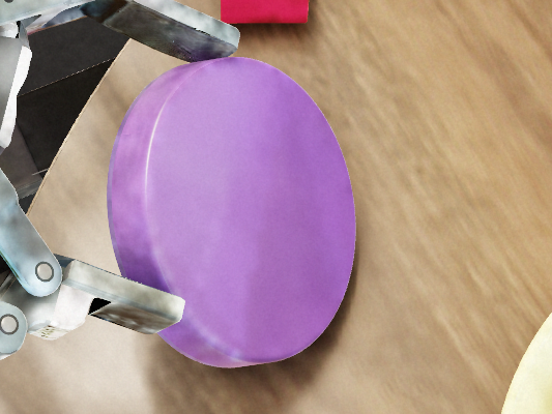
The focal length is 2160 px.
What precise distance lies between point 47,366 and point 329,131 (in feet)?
0.378

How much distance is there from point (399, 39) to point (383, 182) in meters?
0.052

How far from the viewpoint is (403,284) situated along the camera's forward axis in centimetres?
68.8

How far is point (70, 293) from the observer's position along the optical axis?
1.957ft

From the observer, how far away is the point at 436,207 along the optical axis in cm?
69.8

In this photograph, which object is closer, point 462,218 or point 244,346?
point 244,346

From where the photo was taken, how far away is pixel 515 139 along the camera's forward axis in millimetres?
707

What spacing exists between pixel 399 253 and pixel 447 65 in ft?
0.224

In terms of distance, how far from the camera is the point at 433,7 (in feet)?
2.373

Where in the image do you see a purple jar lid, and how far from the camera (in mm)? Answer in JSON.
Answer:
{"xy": [252, 253], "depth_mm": 643}

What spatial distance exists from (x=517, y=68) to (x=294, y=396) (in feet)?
0.444

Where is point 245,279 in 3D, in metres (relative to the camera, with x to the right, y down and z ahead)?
(-0.009, 0.022, 0.639)

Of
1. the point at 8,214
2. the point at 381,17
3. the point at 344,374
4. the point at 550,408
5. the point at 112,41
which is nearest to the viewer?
the point at 8,214

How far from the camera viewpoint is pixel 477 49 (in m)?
0.718

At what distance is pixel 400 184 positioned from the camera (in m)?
0.700

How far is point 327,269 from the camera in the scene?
668mm

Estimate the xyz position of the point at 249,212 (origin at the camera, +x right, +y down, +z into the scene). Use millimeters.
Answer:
(-8, 2, 644)

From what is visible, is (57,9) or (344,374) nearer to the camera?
(57,9)
